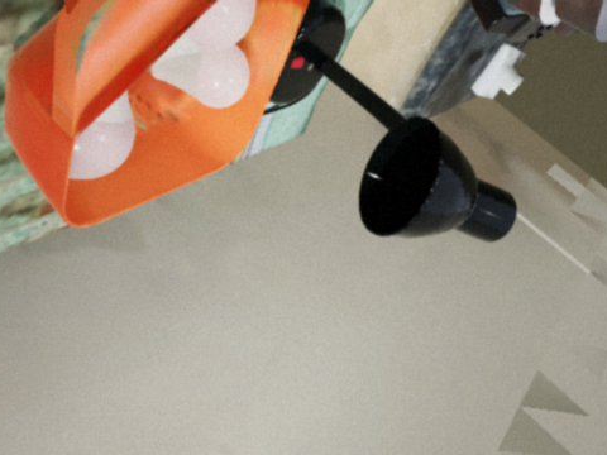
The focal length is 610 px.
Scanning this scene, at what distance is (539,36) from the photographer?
356 mm

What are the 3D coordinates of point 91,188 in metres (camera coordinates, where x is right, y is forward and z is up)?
(-0.178, 0.521, 0.033)

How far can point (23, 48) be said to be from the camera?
1.479 feet

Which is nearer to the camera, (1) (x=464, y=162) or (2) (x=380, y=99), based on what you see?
(1) (x=464, y=162)

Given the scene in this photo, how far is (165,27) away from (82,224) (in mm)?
179

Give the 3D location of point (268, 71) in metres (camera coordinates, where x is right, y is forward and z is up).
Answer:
(-0.032, 0.560, 0.143)

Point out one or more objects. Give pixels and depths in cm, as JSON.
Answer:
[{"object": "black desk lamp", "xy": [423, 182], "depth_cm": 69.5}]

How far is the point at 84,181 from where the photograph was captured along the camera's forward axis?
0.522 m

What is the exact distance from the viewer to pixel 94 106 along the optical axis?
40.2 centimetres

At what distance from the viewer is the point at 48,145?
0.431 metres

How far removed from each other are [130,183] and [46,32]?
0.144 metres

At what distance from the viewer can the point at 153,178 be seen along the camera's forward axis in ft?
1.828

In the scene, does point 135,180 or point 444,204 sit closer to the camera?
point 135,180

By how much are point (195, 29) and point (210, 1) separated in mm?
62

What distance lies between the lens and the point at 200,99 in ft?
1.775

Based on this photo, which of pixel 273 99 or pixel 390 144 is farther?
pixel 273 99

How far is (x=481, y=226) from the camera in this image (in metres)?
0.654
